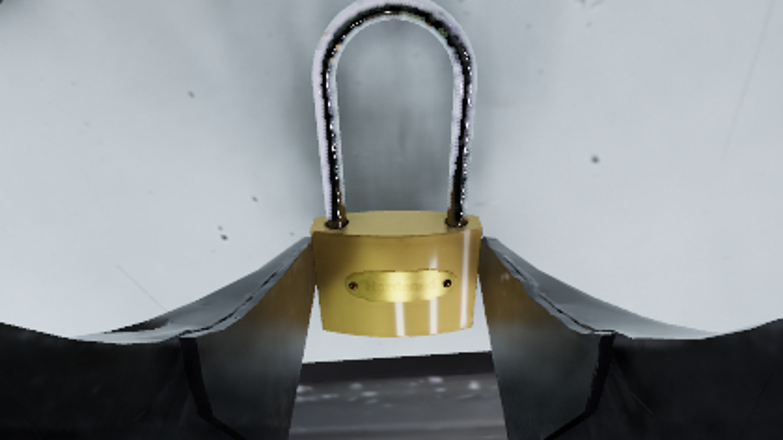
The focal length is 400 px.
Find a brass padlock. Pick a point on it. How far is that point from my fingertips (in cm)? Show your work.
Where the fingertips would meet: pixel (397, 233), depth ≈ 14.1 cm
Brass padlock: pixel (429, 297), depth ≈ 14.1 cm
Forward = object depth - fingertip depth = 14.1 - 14.1 = 0.0 cm
Right of the fingertips ≈ 1.1 cm
Down from the fingertips ≈ 2.2 cm
Distance = sqrt(forward^2 + right^2 + down^2) = sqrt(0.0^2 + 1.1^2 + 2.2^2) = 2.5 cm
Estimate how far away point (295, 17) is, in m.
0.13
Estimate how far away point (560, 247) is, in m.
0.17
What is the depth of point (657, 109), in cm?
14.2
